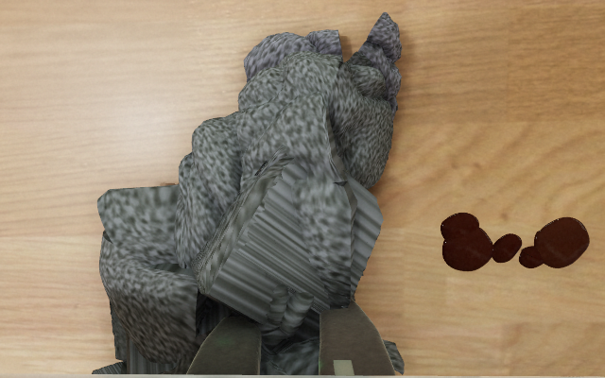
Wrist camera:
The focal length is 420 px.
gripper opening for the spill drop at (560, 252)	2.4 centimetres
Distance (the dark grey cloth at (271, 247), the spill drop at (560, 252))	14.8 centimetres
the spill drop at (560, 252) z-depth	20.5 centimetres
